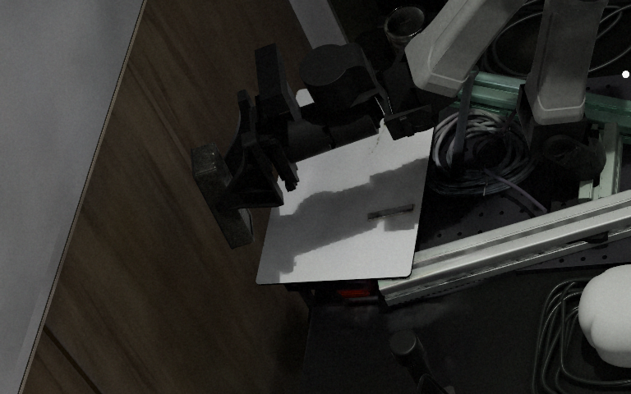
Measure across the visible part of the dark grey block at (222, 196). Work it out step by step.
Real size ≈ 13.2 cm
Edges: (197, 146), (246, 244)
Size in the image = √((246 − 197)² + (244 − 146)²) = 110 px
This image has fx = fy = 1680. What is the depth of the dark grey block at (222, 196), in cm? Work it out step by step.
Depth = focal length × real size ÷ size in the image = 1680 × 13.2 ÷ 110 = 201.6 cm
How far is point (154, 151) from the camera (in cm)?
246.8
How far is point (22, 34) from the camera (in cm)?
212.2
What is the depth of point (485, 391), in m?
1.92
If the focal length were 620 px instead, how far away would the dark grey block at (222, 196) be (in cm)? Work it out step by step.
Depth = focal length × real size ÷ size in the image = 620 × 13.2 ÷ 110 = 74.4 cm
